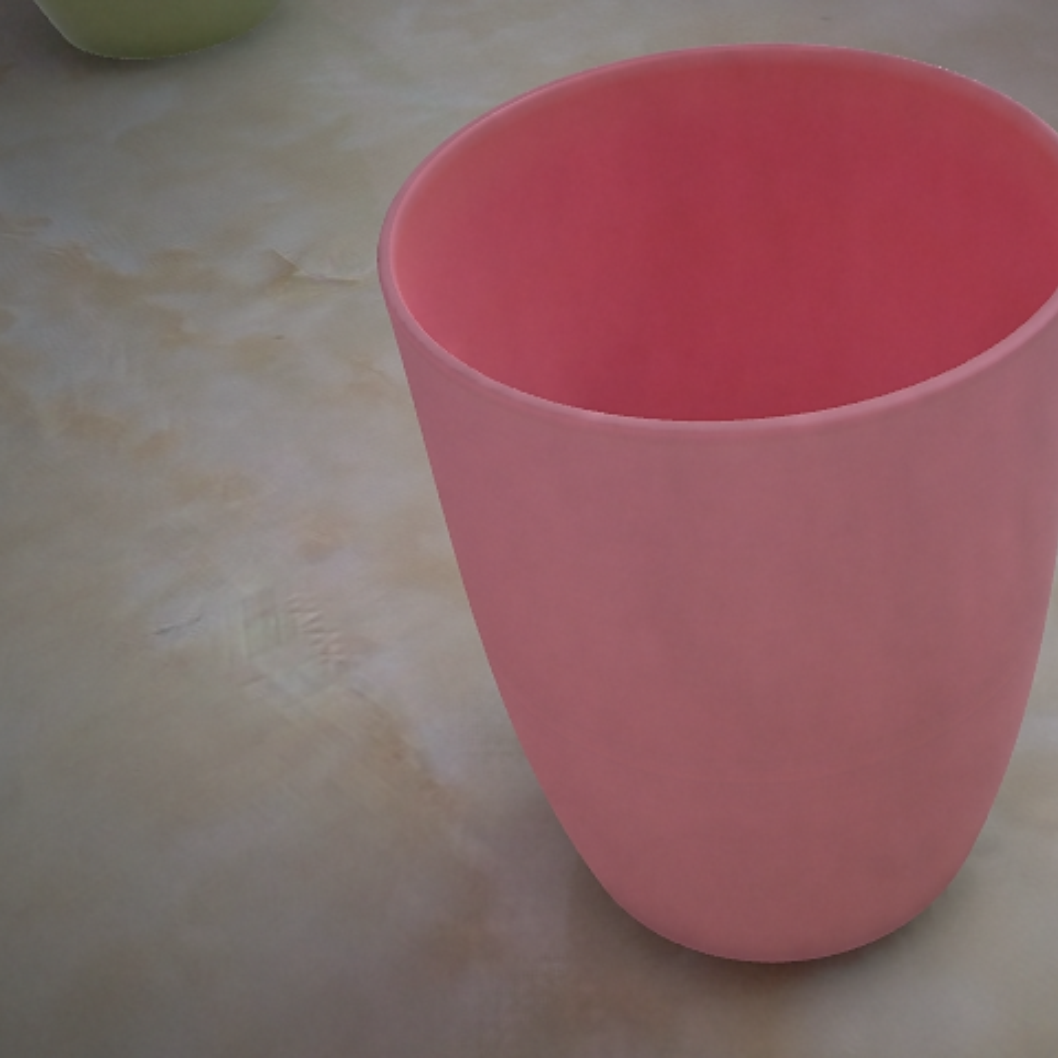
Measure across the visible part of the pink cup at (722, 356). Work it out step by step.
True span ≈ 11.4 cm
Opposite edges: (653, 930), (761, 42)
Span in pixels = √((761 - 653)² + (930 - 42)²) = 895 px
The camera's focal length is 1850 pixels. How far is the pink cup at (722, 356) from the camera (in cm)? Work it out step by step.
Depth = focal length · true span / span in pixels = 1850 · 11.4 / 895 = 23.6 cm
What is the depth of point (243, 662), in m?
0.30
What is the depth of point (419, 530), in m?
0.32
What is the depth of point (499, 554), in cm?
20.0
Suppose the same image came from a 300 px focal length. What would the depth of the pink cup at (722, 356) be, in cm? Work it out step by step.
Depth = focal length · true span / span in pixels = 300 · 11.4 / 895 = 3.8 cm
